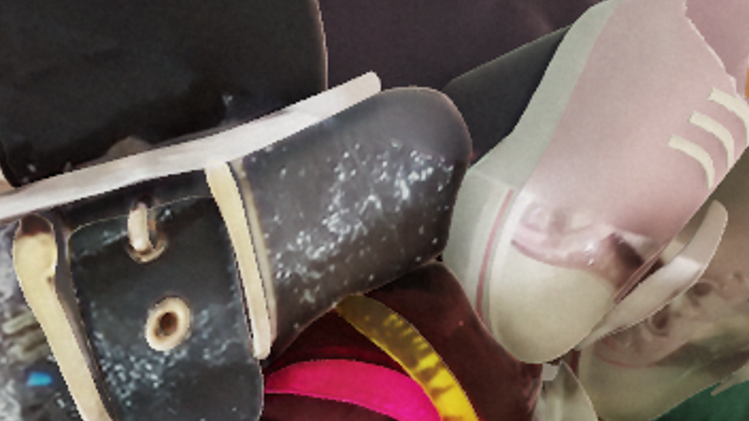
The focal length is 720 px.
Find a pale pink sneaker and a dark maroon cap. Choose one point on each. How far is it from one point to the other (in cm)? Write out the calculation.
Pale pink sneaker: at (530, 243), depth ~ 19.6 cm
Dark maroon cap: at (373, 379), depth ~ 17.8 cm
Offset in the image plane ~ 5.7 cm
Depth offset = 19.6 - 17.8 = 1.8 cm
Total distance = sqrt(offset in the image plane**2 + depth offset**2) = sqrt(5.7**2 + 1.8**2) = 6.0 cm
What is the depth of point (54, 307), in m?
0.14
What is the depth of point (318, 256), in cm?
17.8
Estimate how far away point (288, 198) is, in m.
0.17
